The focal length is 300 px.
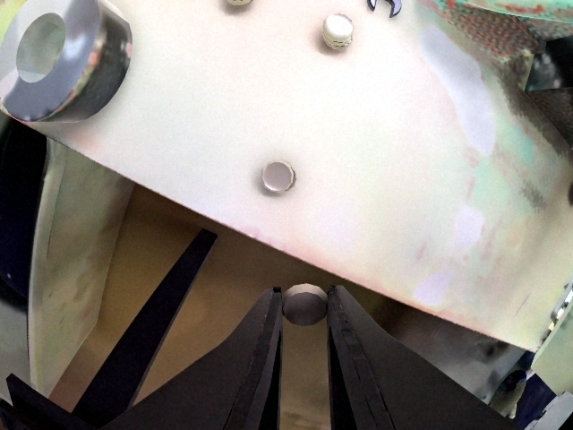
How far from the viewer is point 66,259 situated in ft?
1.845

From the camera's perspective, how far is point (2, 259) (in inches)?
32.97

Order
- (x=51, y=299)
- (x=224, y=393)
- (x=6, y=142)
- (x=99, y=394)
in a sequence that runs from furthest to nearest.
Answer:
1. (x=6, y=142)
2. (x=51, y=299)
3. (x=99, y=394)
4. (x=224, y=393)

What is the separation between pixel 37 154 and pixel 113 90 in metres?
1.058

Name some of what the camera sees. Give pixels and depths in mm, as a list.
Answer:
- small grey disc [298, 298]: 94 mm

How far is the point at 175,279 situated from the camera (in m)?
0.590

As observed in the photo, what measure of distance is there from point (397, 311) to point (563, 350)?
903 mm

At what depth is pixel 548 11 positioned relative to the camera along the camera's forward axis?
6.7cm

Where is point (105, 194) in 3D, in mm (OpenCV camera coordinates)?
(-467, -52, 668)

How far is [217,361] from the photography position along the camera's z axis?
5.1cm

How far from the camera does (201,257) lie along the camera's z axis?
2.443ft

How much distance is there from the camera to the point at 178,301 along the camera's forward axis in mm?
530

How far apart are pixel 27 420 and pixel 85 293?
0.714 m

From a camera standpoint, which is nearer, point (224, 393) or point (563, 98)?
point (224, 393)

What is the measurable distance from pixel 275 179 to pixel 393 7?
120 millimetres

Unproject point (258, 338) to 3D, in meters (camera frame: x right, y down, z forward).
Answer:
(-0.006, 0.027, 0.061)

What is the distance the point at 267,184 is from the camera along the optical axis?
0.474 ft

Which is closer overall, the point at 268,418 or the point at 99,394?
the point at 268,418
